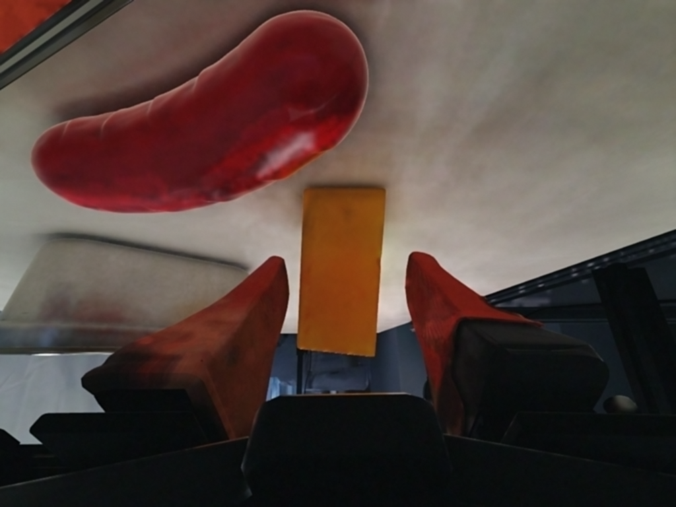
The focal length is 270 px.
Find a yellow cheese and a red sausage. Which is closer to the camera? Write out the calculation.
Yellow cheese: pixel (336, 218), depth: about 11.5 cm
Red sausage: pixel (191, 166), depth: about 6.1 cm
Comparison: 6.1 < 11.5
Answer: red sausage
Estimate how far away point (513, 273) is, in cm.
25.2
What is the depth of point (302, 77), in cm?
4.7
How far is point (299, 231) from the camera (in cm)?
15.9
